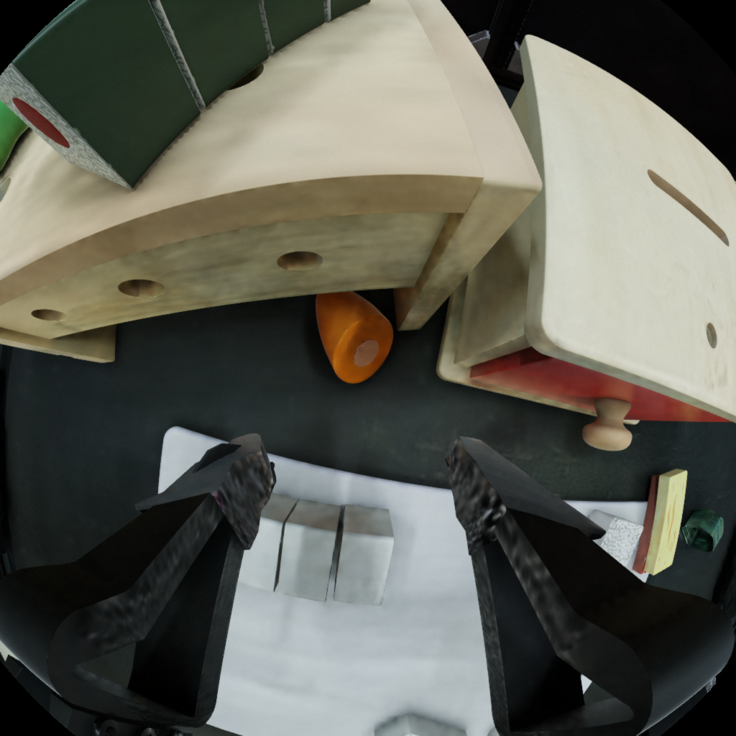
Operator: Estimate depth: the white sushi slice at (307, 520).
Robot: About 4.9 in.
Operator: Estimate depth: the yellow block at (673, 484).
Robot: About 5.4 in.
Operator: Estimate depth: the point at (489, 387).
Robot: About 6.3 in.
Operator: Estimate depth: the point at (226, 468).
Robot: About 2.6 in.
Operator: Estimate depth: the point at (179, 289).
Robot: About 3.5 in.
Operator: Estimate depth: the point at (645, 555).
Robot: About 5.6 in.
